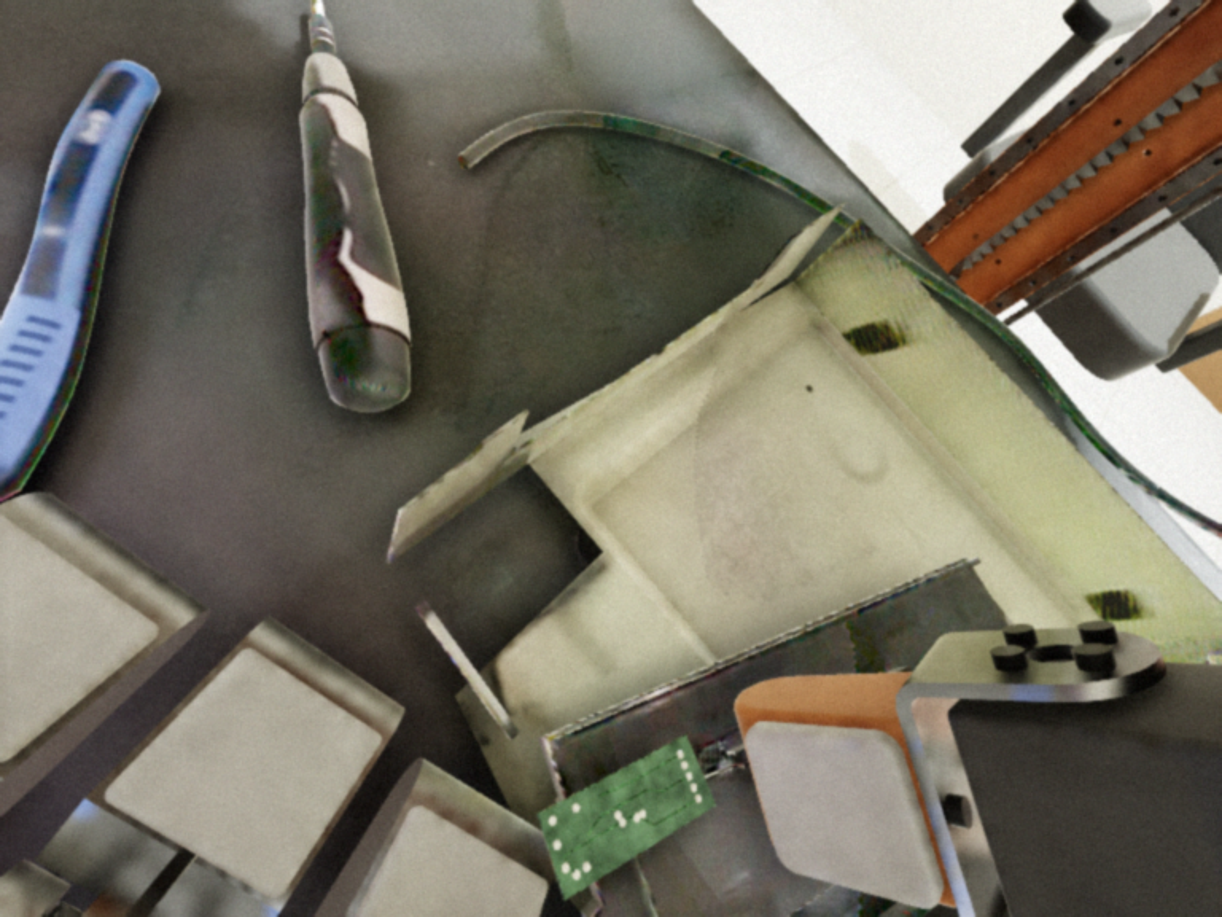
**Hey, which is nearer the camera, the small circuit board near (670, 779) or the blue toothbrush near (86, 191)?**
The small circuit board

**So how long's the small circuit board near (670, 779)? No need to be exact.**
3cm

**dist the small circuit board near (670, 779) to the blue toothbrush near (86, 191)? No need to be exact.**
18cm

